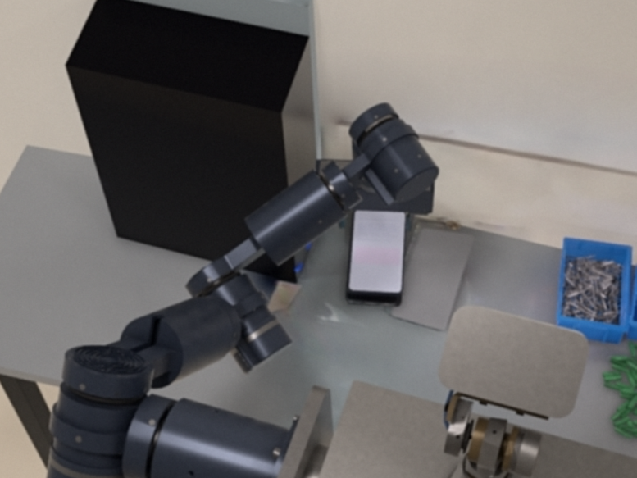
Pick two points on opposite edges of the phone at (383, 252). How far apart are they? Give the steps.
Actual size: about 8.2 cm
Opposite edges: (350, 251), (404, 254)
Apparent size = sqrt((404 - 350)^2 + (254 - 251)^2) = 54 px
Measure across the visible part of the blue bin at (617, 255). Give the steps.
Actual size: about 14.7 cm
Opposite edges: (591, 339), (598, 241)
Apparent size = sqrt((598 - 591)^2 + (339 - 241)^2) = 98 px
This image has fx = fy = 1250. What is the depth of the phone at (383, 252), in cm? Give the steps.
Depth = focal length * actual size / apparent size = 1250 * 8.2 / 54 = 189.8 cm
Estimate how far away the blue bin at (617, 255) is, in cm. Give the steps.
Depth = focal length * actual size / apparent size = 1250 * 14.7 / 98 = 187.5 cm
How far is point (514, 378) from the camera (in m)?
0.985
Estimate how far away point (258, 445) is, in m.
1.227
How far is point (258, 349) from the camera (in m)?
1.528
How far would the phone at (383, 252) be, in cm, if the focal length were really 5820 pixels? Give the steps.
Depth = focal length * actual size / apparent size = 5820 * 8.2 / 54 = 883.8 cm
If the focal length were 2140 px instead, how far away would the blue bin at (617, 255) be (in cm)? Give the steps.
Depth = focal length * actual size / apparent size = 2140 * 14.7 / 98 = 321.0 cm
